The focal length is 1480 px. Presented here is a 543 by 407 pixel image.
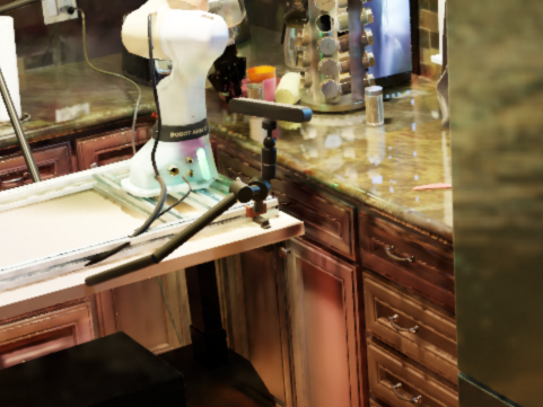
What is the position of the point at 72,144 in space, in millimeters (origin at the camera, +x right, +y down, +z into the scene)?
(-547, -163, 4062)

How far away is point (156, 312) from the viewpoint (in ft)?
14.180

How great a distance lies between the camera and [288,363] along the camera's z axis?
12.590ft

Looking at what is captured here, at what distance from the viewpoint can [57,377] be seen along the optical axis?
3351 mm

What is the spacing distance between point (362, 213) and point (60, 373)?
780mm

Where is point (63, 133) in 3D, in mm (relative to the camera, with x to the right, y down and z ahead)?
(-563, -191, 3995)

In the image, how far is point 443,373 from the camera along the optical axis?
3.209 m

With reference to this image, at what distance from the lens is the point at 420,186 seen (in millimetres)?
3264

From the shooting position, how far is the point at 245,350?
13.326 ft

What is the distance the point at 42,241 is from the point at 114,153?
0.943 meters

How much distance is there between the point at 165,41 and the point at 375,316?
788mm

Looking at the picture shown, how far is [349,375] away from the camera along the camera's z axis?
3571 mm

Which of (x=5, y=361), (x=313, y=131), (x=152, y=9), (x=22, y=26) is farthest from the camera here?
(x=22, y=26)

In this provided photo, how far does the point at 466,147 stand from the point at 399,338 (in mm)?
785

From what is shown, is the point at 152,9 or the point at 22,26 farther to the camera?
the point at 22,26

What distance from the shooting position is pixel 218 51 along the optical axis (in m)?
3.223

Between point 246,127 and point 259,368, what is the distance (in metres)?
0.682

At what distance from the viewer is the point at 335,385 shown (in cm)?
366.6

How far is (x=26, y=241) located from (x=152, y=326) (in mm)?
1166

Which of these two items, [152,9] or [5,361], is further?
[5,361]

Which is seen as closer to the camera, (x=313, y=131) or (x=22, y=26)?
(x=313, y=131)

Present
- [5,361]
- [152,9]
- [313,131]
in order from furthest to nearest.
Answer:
[5,361] → [313,131] → [152,9]

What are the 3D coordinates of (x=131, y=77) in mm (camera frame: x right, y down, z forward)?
(-411, -372, 4344)
